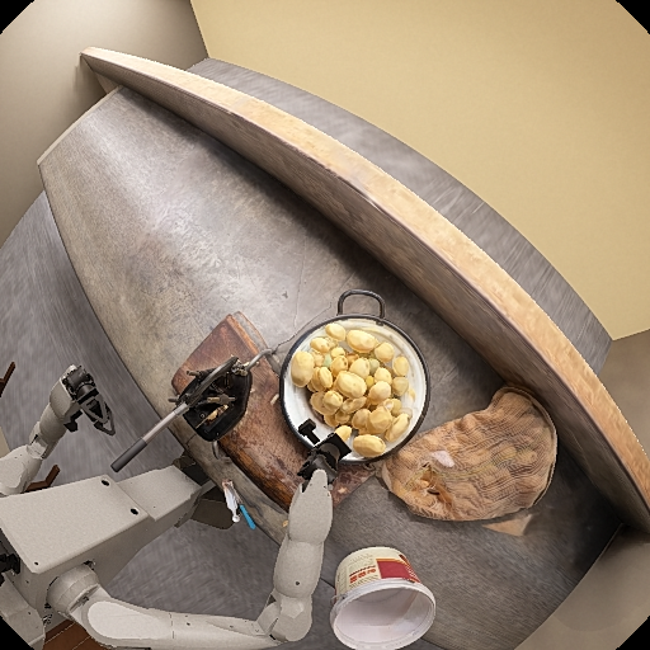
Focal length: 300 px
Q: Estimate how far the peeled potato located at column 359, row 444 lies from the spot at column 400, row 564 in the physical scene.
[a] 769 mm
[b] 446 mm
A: b
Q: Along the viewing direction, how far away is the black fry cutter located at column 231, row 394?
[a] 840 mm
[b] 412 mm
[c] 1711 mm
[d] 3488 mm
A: a
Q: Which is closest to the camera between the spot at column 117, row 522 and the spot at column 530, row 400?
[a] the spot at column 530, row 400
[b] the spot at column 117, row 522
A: b
